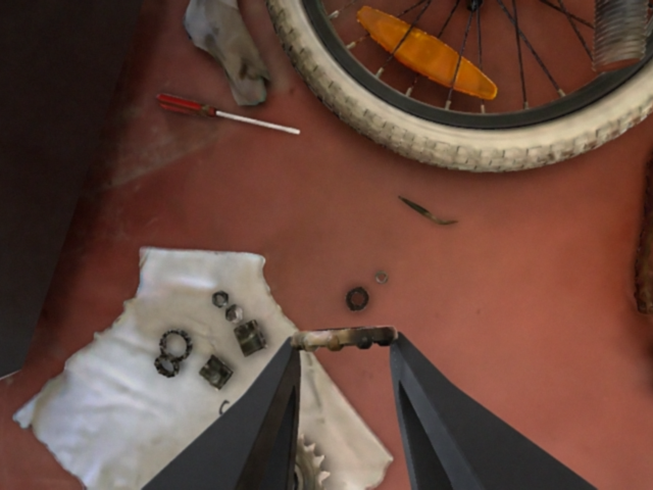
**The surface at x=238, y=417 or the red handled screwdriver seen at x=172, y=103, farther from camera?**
the red handled screwdriver seen at x=172, y=103

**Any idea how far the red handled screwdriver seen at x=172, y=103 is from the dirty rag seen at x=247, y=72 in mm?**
approx. 78mm

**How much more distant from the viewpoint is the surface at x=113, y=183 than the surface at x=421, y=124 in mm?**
approx. 85mm

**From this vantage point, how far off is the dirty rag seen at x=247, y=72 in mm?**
approx. 291mm

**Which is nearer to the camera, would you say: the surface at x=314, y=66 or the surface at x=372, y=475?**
the surface at x=314, y=66

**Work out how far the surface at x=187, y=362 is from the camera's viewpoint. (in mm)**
approx. 322mm

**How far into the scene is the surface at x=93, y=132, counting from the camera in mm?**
approx. 286mm

